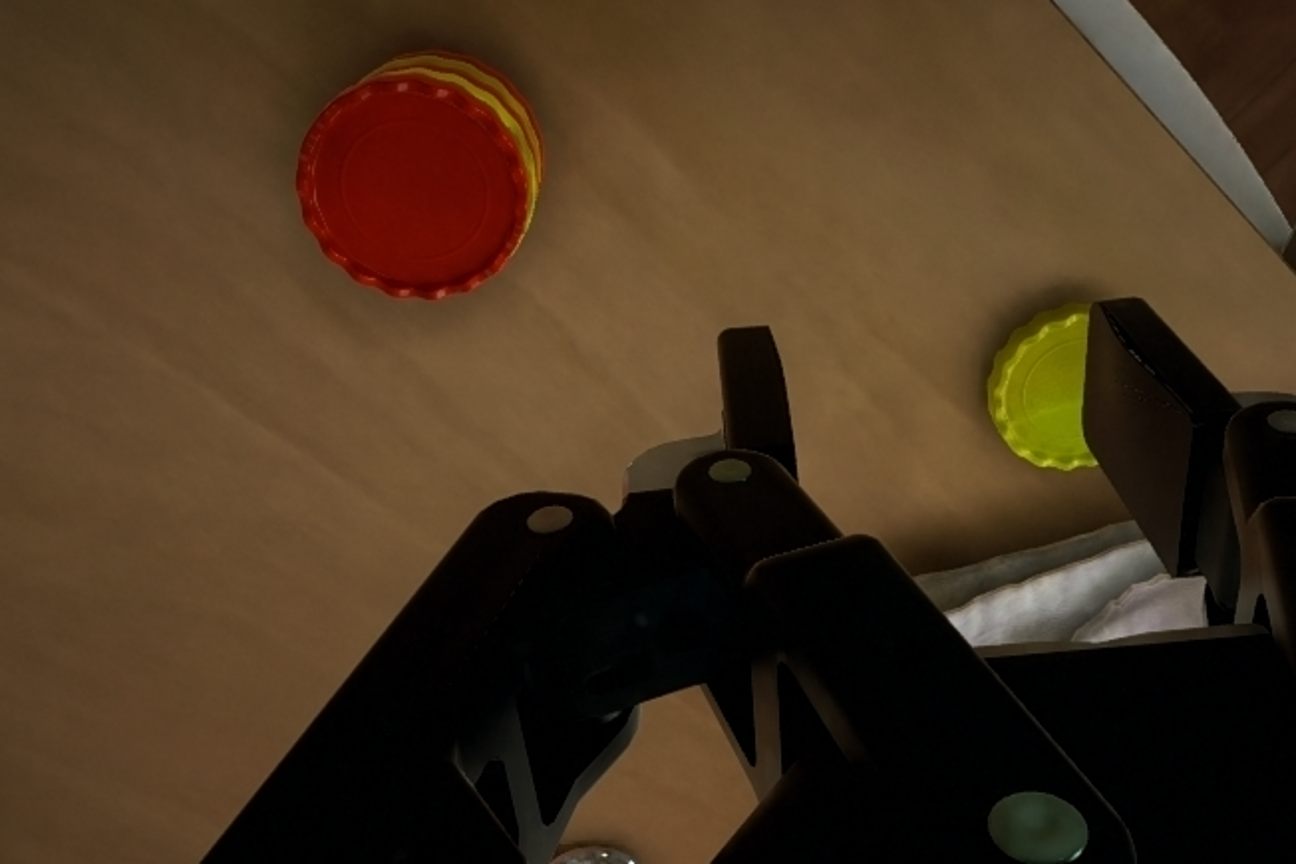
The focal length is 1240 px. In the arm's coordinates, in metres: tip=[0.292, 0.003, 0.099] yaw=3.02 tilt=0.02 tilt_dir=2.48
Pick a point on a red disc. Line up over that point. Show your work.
Red disc: at (452, 217)
Spot straight below the gripper: (863, 244)
Error right in the image: about -0.065 m
Error up in the image: about 0.020 m
Image right, in the arm's axes = (cos(yaw), sin(yaw)) = (cos(3.02), sin(3.02)) = (-0.993, 0.121)
Image up, in the arm's axes = (-sin(yaw), cos(yaw)) = (-0.121, -0.993)
Move = error right * image right + error up * image up = -0.065 * (-0.993, 0.121) + 0.020 * (-0.121, -0.993) = (0.062, -0.028) m
Goal = tip + move = (0.292, 0.003) + (0.062, -0.028) = (0.354, -0.025) m
Distance to move = sqrt(0.062^2 + (-0.028)^2) = 0.068 m
Already lined up (within 0.02 m)? 0.068 >= 0.02, so no
